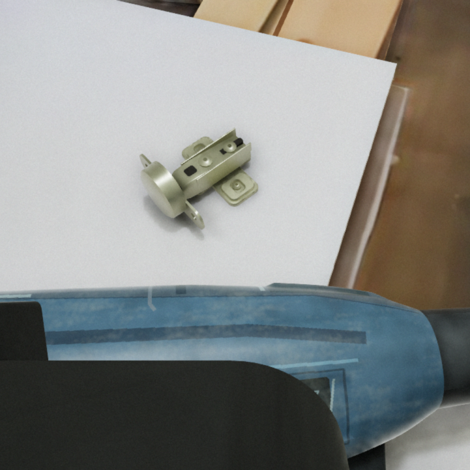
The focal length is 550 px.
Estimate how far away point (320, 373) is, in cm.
20.4
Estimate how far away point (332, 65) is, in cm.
38.0
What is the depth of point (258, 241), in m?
0.32
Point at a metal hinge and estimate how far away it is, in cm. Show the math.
Position in the image: (225, 163)
Endpoints: (150, 197), (244, 171)
Span in the image = √((244 - 150)² + (197 - 171)²) = 98 px
True span ≈ 5.9 cm
Distance from the camera = focal length × true span / span in the image = 550 × 5.9 / 98 = 33.1 cm
